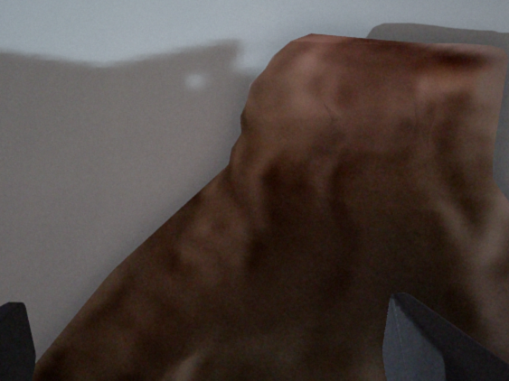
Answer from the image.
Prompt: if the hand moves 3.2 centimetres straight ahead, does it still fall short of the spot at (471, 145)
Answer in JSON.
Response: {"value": true}

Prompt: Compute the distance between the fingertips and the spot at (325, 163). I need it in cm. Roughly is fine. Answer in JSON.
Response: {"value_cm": 7}

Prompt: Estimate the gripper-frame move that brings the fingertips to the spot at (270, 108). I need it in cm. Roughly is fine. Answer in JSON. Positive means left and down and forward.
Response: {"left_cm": -1, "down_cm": -1, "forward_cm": 7}

